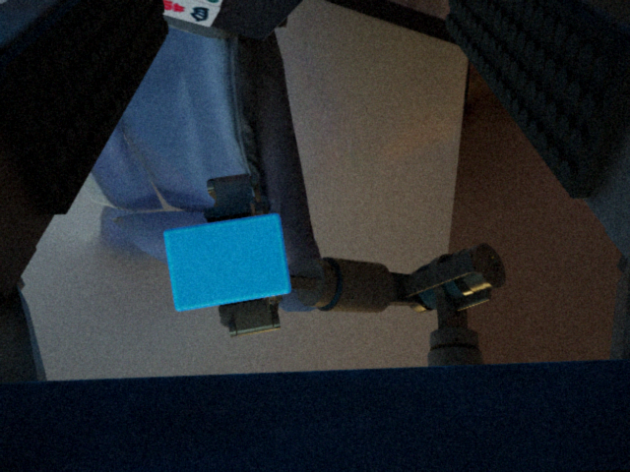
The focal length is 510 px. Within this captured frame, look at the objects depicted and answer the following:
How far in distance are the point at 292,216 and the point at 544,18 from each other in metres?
0.702

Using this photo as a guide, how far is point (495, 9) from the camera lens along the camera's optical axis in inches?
3.61

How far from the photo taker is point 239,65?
0.635m

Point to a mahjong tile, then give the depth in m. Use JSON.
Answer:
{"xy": [259, 258], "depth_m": 0.220}

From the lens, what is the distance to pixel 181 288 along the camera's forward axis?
21.7 centimetres

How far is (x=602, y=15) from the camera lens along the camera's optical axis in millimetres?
64

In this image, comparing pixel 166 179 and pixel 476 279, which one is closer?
pixel 476 279

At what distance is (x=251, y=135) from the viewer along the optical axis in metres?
0.670

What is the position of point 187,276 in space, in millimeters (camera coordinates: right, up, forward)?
(-55, -17, 217)

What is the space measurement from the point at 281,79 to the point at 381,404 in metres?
0.709

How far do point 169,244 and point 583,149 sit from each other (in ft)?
0.592

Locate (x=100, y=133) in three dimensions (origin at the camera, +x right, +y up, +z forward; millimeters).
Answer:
(-33, 16, 78)

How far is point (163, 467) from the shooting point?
0.020m

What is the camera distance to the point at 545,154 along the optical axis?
76 millimetres

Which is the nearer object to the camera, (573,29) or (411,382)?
(411,382)

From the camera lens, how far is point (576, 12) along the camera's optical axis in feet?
0.221

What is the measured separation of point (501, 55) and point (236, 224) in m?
0.149

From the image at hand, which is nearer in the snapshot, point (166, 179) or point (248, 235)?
point (248, 235)
